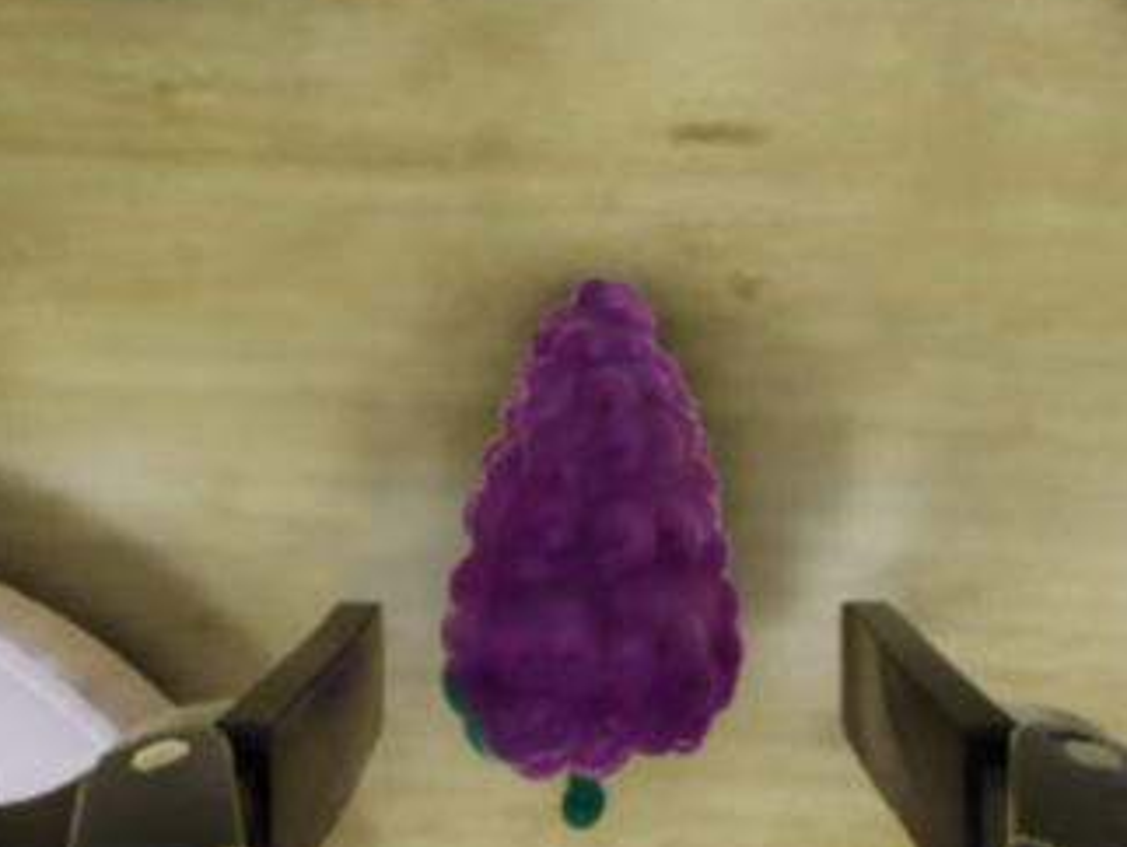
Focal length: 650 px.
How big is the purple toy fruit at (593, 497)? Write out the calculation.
Actual size ≈ 8.7 cm
Opposite edges: (593, 276), (593, 826)
Size in the image = 826 − 276 = 550 px
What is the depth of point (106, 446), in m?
0.130
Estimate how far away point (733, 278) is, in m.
0.128
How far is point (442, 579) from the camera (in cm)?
12.9
